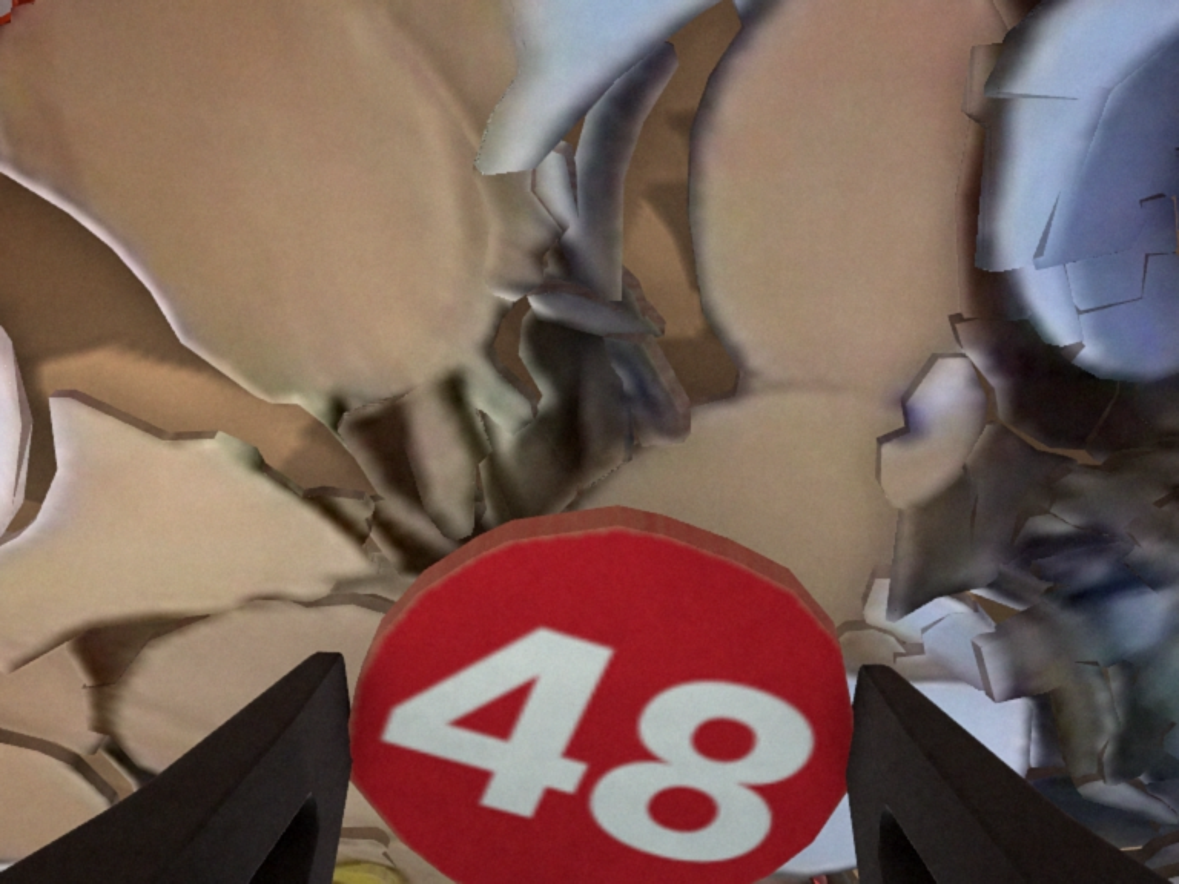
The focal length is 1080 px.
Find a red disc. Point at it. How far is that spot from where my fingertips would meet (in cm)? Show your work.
Where the fingertips would meet: pixel (599, 702), depth ≈ 11.6 cm
Red disc: pixel (720, 758), depth ≈ 11.7 cm
Forward = object depth - fingertip depth = 11.7 - 11.6 = 0.1 cm
Right of the fingertips ≈ 1.3 cm
Down from the fingertips ≈ 0.6 cm
Straight-line distance = √(forward² + right² + down²) = √(0.1² + 1.3² + 0.6²) = 1.4 cm
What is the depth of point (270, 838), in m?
0.091
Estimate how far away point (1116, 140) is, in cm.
13.2
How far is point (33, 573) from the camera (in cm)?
14.9
